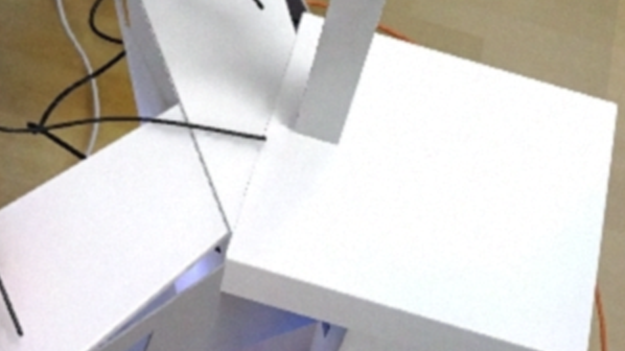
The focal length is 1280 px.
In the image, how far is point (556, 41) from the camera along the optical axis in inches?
89.01

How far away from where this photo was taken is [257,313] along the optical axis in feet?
3.931

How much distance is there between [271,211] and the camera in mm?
1062

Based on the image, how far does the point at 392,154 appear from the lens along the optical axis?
43.97 inches

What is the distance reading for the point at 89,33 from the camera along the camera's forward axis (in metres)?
2.092

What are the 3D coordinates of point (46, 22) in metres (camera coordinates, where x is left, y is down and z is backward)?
(0.433, -0.250, -2.090)

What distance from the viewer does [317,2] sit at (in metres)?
2.175

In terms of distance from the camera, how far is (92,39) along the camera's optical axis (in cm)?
208.6

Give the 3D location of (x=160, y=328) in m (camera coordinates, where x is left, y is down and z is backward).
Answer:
(0.124, 0.125, -1.038)

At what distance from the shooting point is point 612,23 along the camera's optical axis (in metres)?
2.307

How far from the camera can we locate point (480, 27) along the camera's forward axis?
7.373 feet

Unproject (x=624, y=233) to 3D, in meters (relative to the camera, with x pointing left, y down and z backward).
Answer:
(-0.495, 0.092, -2.053)
